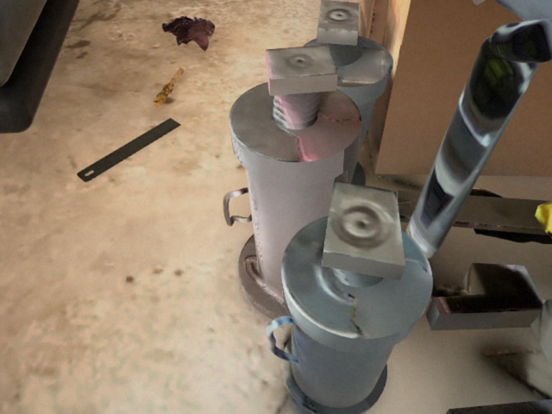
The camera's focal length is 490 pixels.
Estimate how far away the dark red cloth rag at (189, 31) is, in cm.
102.0
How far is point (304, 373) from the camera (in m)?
0.476
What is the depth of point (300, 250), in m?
0.381
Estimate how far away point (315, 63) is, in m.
0.428
